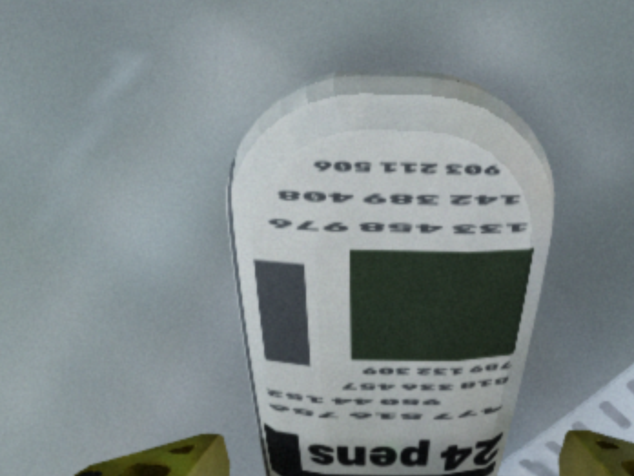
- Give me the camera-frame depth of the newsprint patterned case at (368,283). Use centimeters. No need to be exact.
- 9 cm.
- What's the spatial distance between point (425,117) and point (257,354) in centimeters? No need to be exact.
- ~6 cm
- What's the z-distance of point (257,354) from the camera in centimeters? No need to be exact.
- I'd estimate 11 cm.
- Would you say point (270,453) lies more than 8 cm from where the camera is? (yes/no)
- yes
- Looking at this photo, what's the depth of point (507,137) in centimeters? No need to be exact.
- Looks like 8 cm.
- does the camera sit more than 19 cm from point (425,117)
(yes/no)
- no
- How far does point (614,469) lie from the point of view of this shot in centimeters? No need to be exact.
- It's about 10 cm away.
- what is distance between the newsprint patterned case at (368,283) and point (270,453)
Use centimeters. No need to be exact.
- Best guess: 5 cm.
